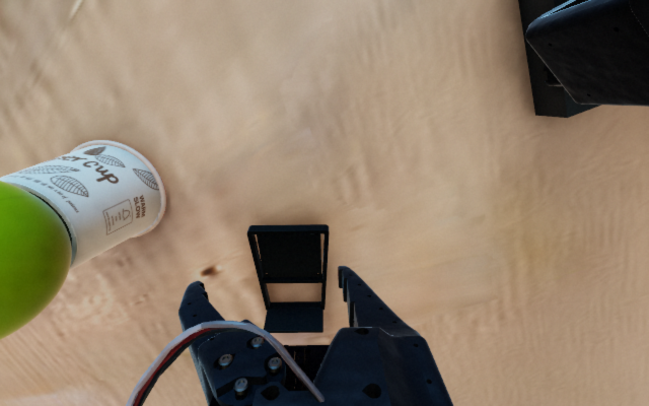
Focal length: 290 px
Question: Which has the larger distance to the camera, pixel column 0, row 32 or pixel column 641, row 172?
Answer: pixel column 641, row 172

Question: the depth at pixel column 88, row 92 in millimetres?
Answer: 163 millimeters

Question: Find the depth of pixel column 67, row 396. In millimetres, please.
Answer: 241 millimeters

